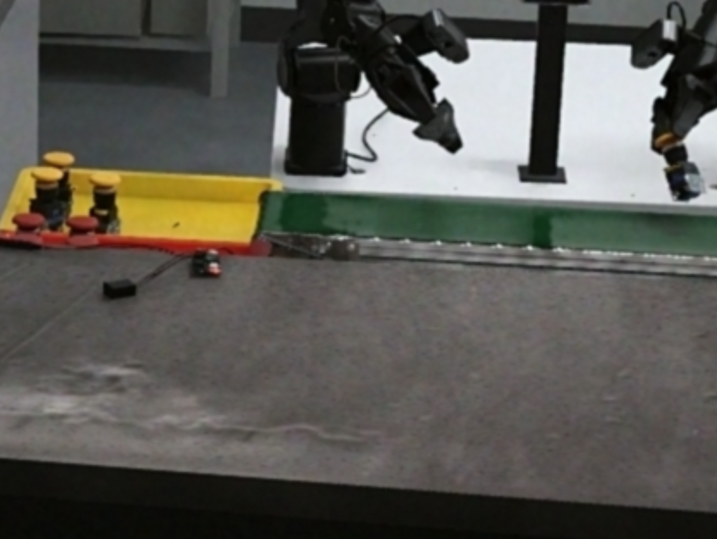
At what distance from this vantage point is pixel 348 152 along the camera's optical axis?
4.138 metres

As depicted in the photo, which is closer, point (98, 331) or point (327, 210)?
point (98, 331)

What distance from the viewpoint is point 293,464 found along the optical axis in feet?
9.842

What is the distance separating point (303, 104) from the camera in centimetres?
407.8

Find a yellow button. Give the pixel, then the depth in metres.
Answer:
(686, 176), 3.715 metres

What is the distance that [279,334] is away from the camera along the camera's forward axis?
10.844ft

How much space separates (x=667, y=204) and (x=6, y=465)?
1.315 m

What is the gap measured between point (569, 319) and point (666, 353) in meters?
0.126

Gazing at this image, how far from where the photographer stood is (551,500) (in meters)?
2.950

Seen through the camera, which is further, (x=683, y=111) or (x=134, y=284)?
(x=683, y=111)

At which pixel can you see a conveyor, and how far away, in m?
(652,262), 3.671 m

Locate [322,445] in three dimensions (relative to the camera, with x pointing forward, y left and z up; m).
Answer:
(3.044, 0.033, -0.163)

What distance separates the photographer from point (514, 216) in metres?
3.770

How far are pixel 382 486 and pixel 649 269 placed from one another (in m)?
0.794

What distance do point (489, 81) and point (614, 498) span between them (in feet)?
5.402

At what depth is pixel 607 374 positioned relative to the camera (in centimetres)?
324.3

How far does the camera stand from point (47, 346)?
10.649 feet

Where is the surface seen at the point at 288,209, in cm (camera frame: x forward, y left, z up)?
(375.4, 8.1, 6.9)

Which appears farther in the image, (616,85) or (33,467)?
(616,85)
